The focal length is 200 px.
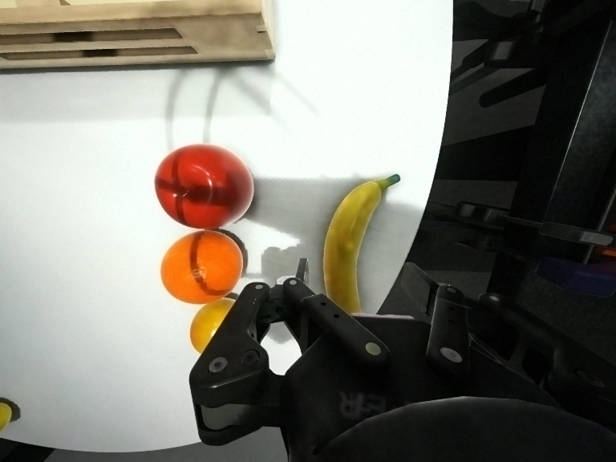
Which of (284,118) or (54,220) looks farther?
(54,220)

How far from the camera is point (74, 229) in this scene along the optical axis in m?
0.231

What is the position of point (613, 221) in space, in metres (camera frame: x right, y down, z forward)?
(0.291, -0.009, 0.188)

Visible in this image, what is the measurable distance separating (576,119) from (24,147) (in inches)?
21.30

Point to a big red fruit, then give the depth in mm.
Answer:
[218,184], 151 mm

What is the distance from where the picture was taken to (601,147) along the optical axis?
18.2 cm

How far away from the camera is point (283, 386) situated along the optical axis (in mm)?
62

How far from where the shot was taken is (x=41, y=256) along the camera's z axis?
0.793 feet

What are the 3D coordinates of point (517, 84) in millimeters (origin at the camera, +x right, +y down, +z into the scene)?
(284, -198, 267)

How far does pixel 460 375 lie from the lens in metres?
0.060

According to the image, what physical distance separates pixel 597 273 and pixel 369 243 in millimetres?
176

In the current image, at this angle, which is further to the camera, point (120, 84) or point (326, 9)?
point (120, 84)

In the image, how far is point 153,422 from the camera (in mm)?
316

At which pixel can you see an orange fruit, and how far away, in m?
(188, 278), 0.162 m

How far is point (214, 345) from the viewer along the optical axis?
70 millimetres

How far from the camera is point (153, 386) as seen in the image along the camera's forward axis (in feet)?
0.967

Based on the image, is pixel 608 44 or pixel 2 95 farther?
pixel 2 95

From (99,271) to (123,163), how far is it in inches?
5.61

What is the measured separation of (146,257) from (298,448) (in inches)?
10.72

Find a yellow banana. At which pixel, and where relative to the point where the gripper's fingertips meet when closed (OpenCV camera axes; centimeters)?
[361, 212], offset (1.1, -4.7, 1.2)
